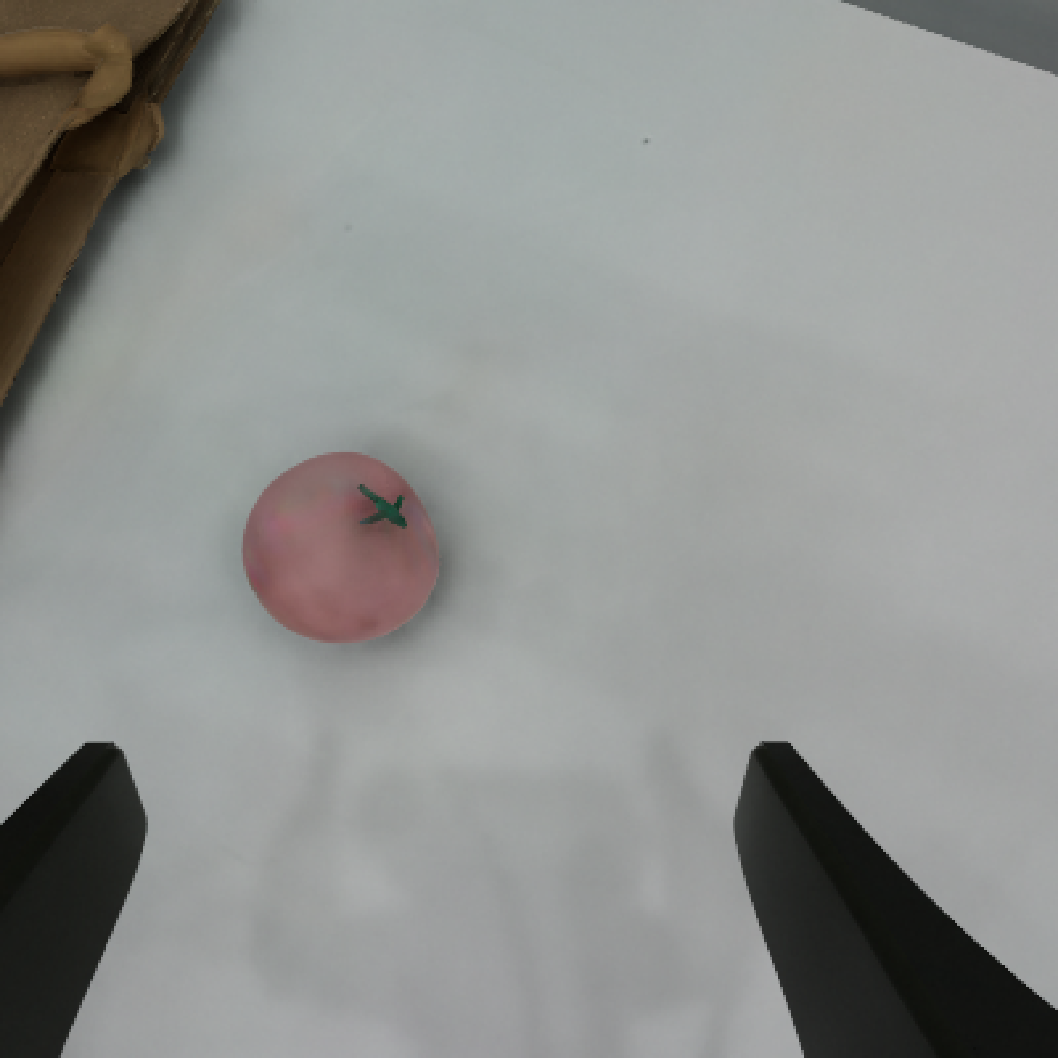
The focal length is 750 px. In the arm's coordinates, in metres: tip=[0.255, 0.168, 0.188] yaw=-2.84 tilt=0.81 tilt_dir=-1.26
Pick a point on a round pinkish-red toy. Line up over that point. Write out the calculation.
Round pinkish-red toy: pixel (339, 525)
Spot straight below the gripper: (461, 760)
Error right in the image ≈ -0.034 m
Error up in the image ≈ 0.067 m
Image right, in the arm's axes = (cos(yaw), sin(yaw)) = (cos(-2.84), sin(-2.84)) = (-0.955, -0.297)
Image up, in the arm's axes = (-sin(yaw), cos(yaw)) = (0.297, -0.955)
Move = error right × image right + error up × image up = -0.034 × (-0.955, -0.297) + 0.067 × (0.297, -0.955) = (0.052, -0.054) m
New position = tip + move = (0.255, 0.168) + (0.052, -0.054) = (0.307, 0.114) m
Length of the move = √(0.052² + (-0.054)²) = 0.075 m
Lined up before moving (within 0.02 m)? 0.075 ≥ 0.02, so no
